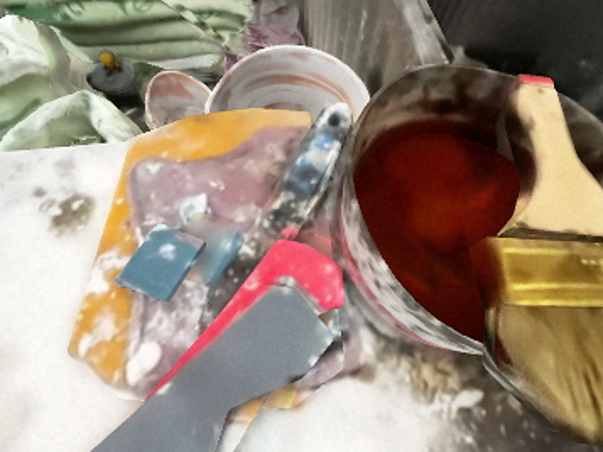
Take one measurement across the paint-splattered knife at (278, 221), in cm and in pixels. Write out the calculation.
Actual size ≈ 2.7 cm
Edge pixels: (261, 212), (298, 233)
Size in the image = sqrt((298 - 261)^2 + (233 - 212)^2) = 43 px
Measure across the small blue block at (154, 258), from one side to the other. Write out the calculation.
Actual size ≈ 3.2 cm
Edge pixels: (138, 248), (184, 278)
Size in the image = sqrt((184 - 138)^2 + (278 - 248)^2) = 55 px
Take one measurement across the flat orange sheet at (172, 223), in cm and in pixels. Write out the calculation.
Actual size ≈ 18.2 cm
Edge pixels: (93, 374), (233, 109)
Size in the image = sqrt((233 - 93)^2 + (374 - 109)^2) = 300 px
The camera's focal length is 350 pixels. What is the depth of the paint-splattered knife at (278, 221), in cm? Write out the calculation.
Distance = focal length * actual size / size in the image = 350 * 2.7 / 43 = 22.0 cm
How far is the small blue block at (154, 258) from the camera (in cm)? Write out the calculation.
Distance = focal length * actual size / size in the image = 350 * 3.2 / 55 = 20.4 cm
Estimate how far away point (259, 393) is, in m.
0.18
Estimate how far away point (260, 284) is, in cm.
19.6
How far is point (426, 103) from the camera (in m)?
0.23
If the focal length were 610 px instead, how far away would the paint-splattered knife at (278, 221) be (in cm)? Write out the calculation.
Distance = focal length * actual size / size in the image = 610 * 2.7 / 43 = 38.3 cm
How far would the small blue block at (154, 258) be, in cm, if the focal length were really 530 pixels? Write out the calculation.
Distance = focal length * actual size / size in the image = 530 * 3.2 / 55 = 30.8 cm
